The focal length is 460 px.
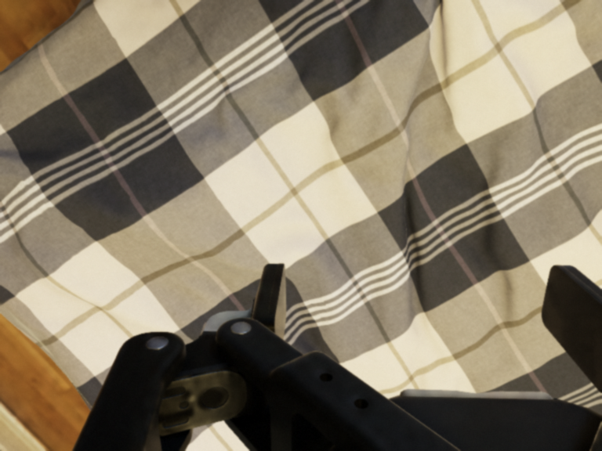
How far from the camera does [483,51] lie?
18.33 inches

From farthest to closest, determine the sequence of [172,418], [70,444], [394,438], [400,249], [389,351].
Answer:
1. [70,444]
2. [389,351]
3. [400,249]
4. [172,418]
5. [394,438]

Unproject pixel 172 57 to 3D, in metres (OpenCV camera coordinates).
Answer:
(-0.141, -0.183, 0.503)

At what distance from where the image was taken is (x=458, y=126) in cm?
51.4

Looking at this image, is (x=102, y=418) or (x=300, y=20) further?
(x=300, y=20)

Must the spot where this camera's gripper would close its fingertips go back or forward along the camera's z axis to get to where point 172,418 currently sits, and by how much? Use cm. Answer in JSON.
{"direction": "back", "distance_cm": 6.1}

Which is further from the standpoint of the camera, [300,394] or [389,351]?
[389,351]

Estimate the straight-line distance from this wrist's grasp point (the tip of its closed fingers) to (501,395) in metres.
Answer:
0.075

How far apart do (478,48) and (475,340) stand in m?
0.361

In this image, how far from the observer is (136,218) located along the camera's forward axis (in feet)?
1.686

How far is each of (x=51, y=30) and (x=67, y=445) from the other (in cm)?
142.6

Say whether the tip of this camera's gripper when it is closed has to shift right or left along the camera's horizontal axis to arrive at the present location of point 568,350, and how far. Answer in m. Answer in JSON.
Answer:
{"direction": "right", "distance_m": 0.042}

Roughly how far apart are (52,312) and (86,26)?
349 millimetres

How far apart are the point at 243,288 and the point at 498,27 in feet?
1.343

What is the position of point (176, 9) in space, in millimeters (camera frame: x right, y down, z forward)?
(-132, -229, 489)

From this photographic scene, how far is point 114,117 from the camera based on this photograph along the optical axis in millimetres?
511

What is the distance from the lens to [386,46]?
47.9cm

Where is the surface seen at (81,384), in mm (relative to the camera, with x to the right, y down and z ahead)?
(-292, 213, 616)

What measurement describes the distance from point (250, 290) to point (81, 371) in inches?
9.96

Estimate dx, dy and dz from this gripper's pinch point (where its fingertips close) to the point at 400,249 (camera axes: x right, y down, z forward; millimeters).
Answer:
(86, 13, 408)

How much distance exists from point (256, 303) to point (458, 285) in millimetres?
507

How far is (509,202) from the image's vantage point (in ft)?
1.758

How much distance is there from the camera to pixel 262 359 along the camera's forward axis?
0.321 feet

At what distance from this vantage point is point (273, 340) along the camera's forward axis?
4.11 inches

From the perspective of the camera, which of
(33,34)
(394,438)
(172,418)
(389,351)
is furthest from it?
(33,34)

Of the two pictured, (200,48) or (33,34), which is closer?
(200,48)

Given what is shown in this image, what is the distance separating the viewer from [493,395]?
9.2cm
